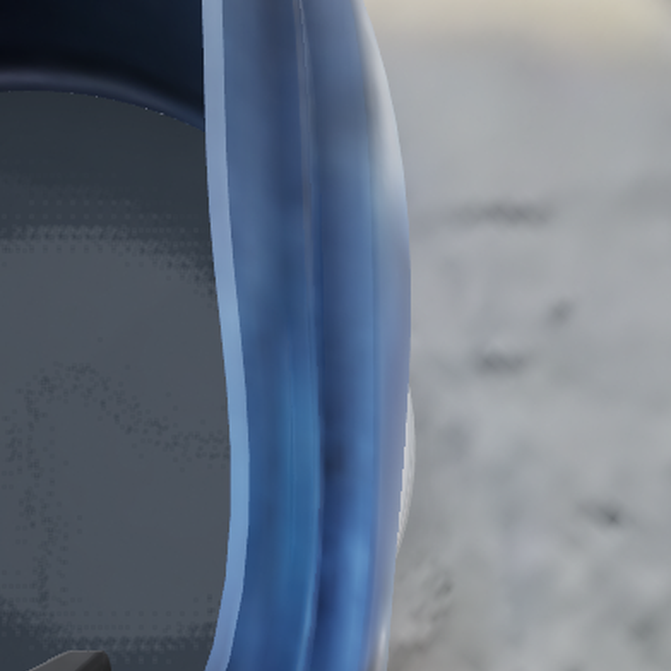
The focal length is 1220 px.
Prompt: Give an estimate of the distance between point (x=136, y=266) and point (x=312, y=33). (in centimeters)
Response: 21.4

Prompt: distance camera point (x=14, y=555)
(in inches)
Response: 13.1

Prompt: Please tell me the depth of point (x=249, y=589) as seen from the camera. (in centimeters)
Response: 11.6

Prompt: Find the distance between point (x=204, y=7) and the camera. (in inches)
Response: 4.8

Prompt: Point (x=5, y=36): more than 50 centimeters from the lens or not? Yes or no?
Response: no

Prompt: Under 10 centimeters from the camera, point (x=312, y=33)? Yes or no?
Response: no

